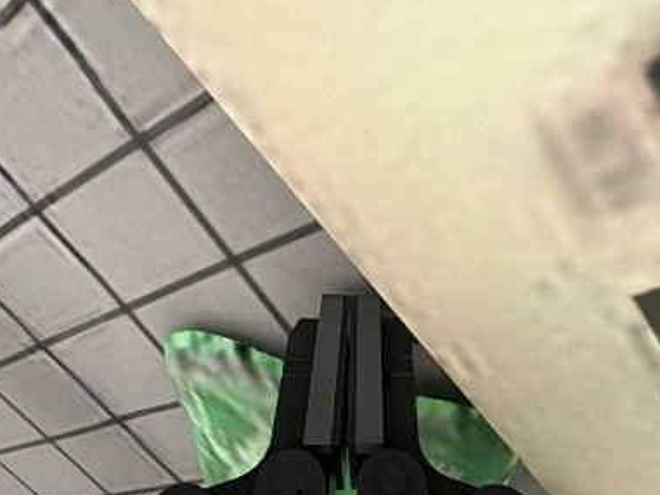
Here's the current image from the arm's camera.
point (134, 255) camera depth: 15.6 cm
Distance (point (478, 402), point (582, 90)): 5.6 cm
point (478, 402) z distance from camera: 9.3 cm
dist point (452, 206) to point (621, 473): 5.8 cm
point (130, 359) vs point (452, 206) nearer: Point (452, 206)
